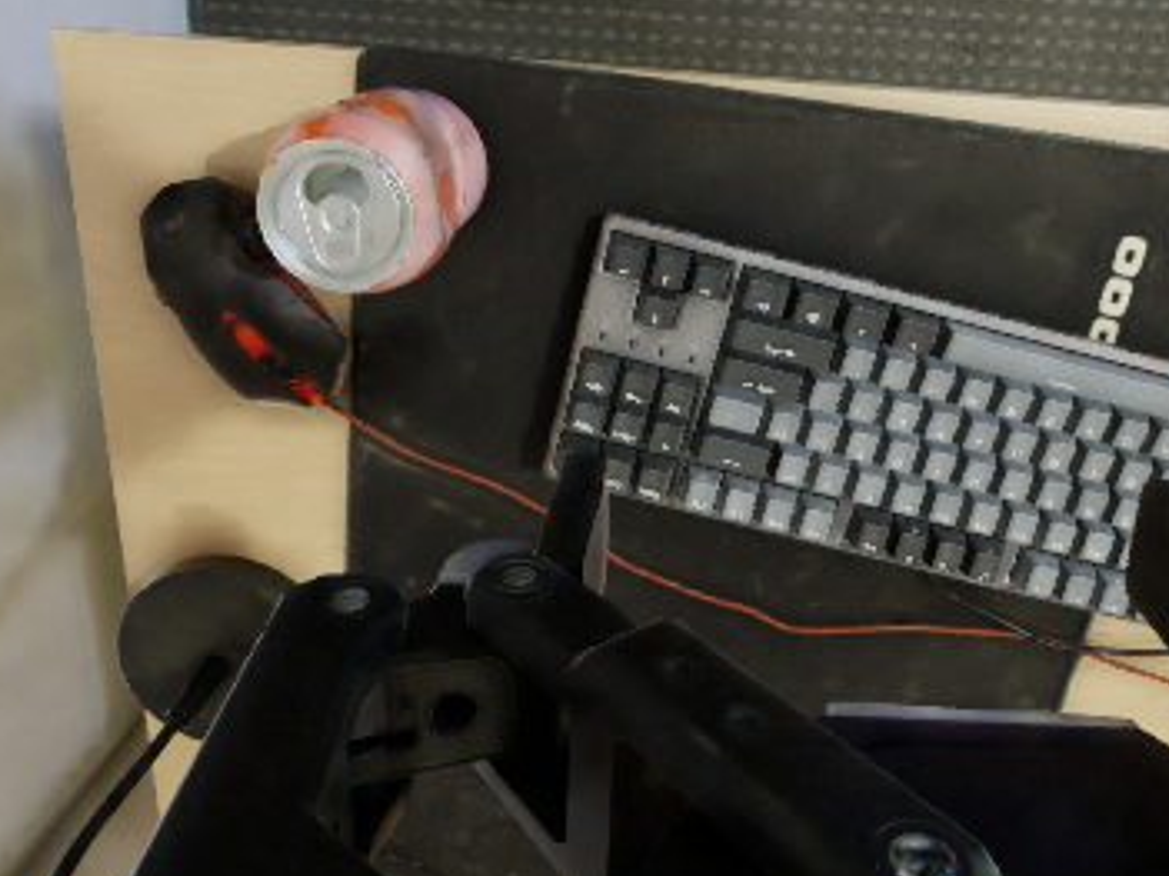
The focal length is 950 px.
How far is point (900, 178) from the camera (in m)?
0.433
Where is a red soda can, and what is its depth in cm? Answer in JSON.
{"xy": [388, 164], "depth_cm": 32.0}
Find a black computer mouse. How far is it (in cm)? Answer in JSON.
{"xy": [228, 274], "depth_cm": 42.9}
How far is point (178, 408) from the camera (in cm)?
49.2
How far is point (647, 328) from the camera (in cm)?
44.0
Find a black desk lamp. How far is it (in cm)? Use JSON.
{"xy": [211, 637], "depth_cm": 51.2}
